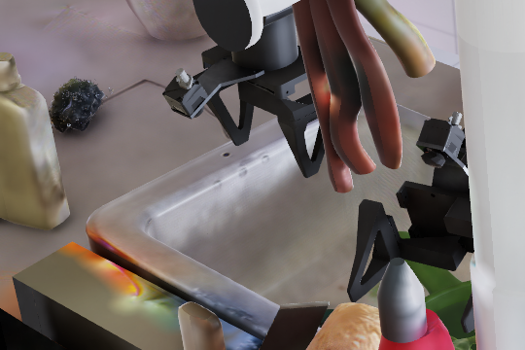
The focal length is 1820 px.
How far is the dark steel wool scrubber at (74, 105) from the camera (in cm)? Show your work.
Real span: about 4.7 cm
Opposite edges: (56, 92), (91, 117)
Span in pixels = sqrt((91 - 56)^2 + (117 - 92)^2) = 43 px
Depth = focal length * real span / span in pixels = 1820 * 4.7 / 43 = 198.9 cm
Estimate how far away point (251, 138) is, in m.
1.73
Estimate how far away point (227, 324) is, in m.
1.48
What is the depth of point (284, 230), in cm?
174.5
